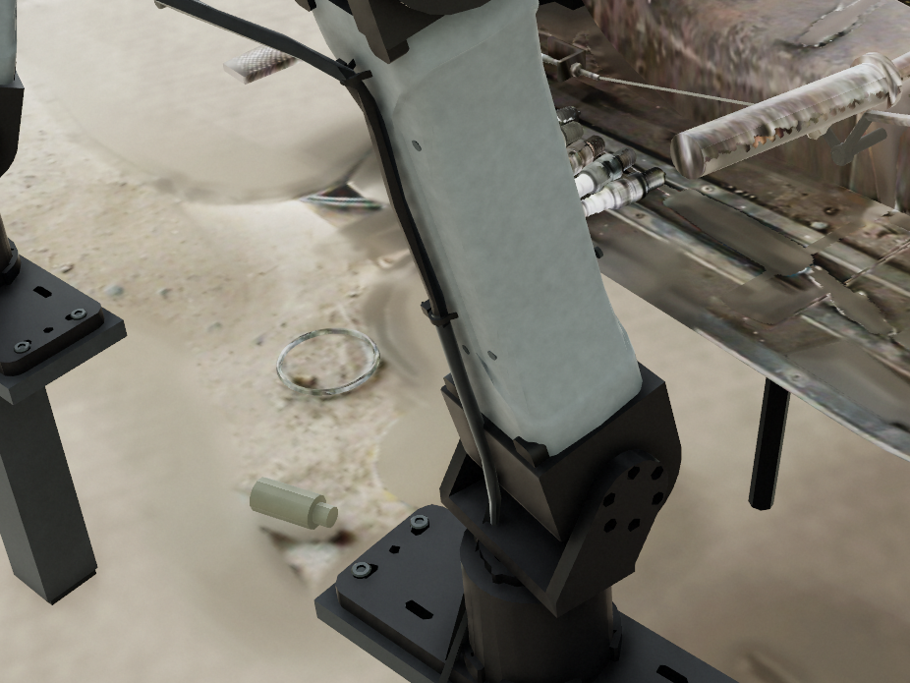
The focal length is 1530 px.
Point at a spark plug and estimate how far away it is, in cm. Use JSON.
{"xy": [603, 199], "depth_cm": 95.6}
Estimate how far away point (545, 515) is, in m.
0.58
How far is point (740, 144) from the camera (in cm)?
84.5
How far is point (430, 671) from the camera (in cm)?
66.9
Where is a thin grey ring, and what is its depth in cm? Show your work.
Location: (374, 366)
Endpoints: (277, 362), (379, 362)
Size in the image = 379 − 277 = 102 px
Actual size ≈ 8.5 cm
Distance = focal length × actual size ÷ size in the image = 1530 × 8.5 ÷ 102 = 127.5 cm
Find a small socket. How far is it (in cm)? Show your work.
Location: (278, 494)
Endpoints: (251, 491), (336, 518)
Size in the image = √((336 − 251)² + (518 − 491)²) = 89 px
Actual size ≈ 6.6 cm
Distance = focal length × actual size ÷ size in the image = 1530 × 6.6 ÷ 89 = 113.5 cm
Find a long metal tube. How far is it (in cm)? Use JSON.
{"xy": [876, 78], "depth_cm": 90.2}
